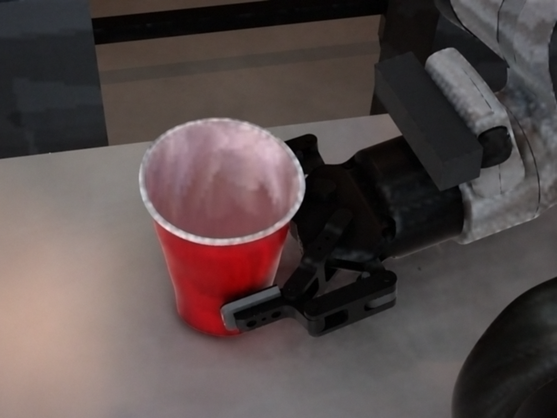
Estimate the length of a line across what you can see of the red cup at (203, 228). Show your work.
Actual size ≈ 12.9 cm
Opposite edges: (176, 306), (243, 120)
Size in the image = √((243 - 176)² + (306 - 120)²) = 198 px
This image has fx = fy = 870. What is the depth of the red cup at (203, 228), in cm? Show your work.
Distance from the camera = focal length · actual size / size in the image = 870 · 12.9 / 198 = 56.7 cm
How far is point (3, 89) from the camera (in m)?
0.882
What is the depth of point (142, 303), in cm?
58.8
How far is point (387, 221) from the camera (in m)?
0.546
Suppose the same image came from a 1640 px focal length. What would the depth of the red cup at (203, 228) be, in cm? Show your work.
Distance from the camera = focal length · actual size / size in the image = 1640 · 12.9 / 198 = 106.8 cm
